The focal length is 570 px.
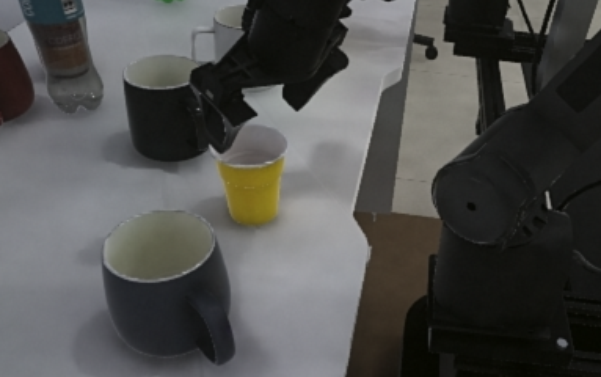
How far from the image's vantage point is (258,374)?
0.45 metres

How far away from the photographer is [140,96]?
0.63 m

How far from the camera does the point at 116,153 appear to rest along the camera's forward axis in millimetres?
685

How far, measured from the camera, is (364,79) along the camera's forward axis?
0.84 meters

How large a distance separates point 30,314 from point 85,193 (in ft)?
0.53

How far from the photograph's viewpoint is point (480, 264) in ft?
1.26

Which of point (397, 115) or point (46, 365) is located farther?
point (397, 115)

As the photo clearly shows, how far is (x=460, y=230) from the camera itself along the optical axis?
0.36 metres

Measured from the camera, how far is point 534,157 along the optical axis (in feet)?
1.02

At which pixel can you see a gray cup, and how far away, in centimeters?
[159, 303], 41.5 centimeters

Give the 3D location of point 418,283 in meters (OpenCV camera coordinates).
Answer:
(0.308, 0.248, 1.458)

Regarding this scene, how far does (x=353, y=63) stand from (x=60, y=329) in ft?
1.87

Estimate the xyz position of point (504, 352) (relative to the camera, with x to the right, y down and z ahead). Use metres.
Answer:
(0.158, 0.127, 0.422)

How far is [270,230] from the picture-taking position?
1.898 feet

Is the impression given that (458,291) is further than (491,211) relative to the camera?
Yes

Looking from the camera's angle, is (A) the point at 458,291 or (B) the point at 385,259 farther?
(B) the point at 385,259

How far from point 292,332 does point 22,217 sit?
0.987 feet

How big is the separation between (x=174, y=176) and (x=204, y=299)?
0.862 ft
